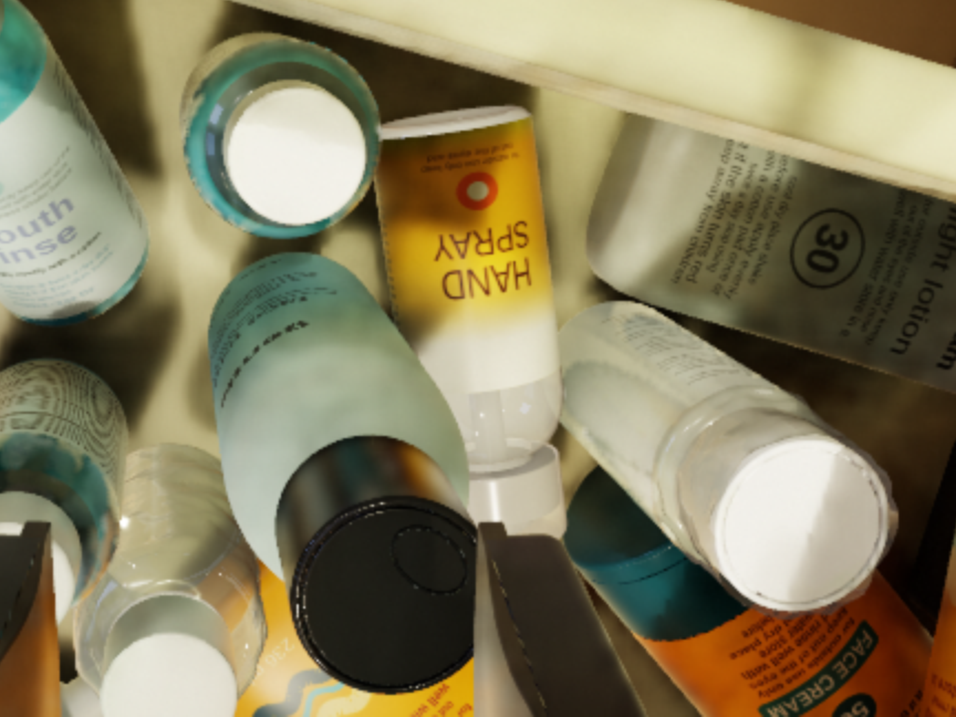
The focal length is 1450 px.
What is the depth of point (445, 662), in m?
0.186
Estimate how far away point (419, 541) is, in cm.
18.3
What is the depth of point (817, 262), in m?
0.310
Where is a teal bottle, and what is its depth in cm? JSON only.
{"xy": [23, 164], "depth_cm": 26.2}
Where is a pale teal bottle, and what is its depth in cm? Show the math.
Pixel: (264, 333)
Edge pixels: (219, 439), (420, 361)
Apparent size = √((420 - 219)² + (439 - 361)²) = 216 px
Real size ≈ 3.6 cm
Distance = focal length × real size / apparent size = 1450 × 3.6 / 216 = 24.2 cm
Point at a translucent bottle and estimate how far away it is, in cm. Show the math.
Pixel: (611, 379)
Edge pixels: (598, 462), (687, 329)
Apparent size = √((687 - 598)² + (462 - 329)²) = 160 px
Real size ≈ 3.4 cm
Distance = focal length × real size / apparent size = 1450 × 3.4 / 160 = 30.8 cm
